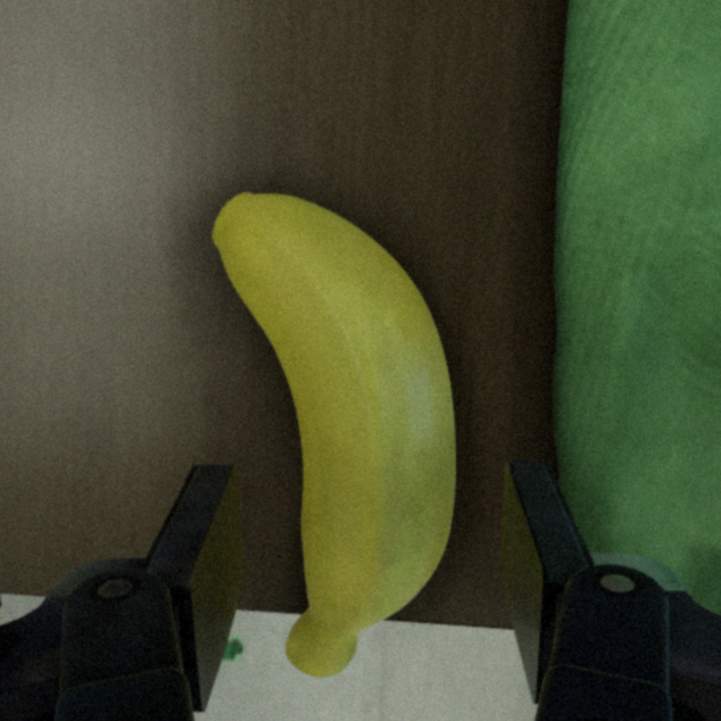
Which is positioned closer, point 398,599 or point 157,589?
point 157,589

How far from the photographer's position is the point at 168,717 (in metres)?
0.078

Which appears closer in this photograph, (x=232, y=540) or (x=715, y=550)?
(x=232, y=540)

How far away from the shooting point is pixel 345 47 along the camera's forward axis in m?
0.167

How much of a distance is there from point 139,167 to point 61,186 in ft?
0.052

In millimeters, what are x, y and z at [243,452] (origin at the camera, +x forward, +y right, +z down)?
(186, -25, 19)

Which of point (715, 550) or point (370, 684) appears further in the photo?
point (370, 684)

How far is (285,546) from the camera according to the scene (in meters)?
0.191

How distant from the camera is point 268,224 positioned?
155 millimetres

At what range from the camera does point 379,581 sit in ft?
0.525

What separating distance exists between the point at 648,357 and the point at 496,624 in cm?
7.1

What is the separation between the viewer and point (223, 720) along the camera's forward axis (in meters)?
1.007

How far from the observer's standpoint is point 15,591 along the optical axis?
0.639 ft

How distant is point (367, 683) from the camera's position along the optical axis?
992 millimetres

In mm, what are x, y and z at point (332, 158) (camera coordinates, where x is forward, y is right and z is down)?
(172, -5, -39)

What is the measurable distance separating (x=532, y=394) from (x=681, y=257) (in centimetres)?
4.2
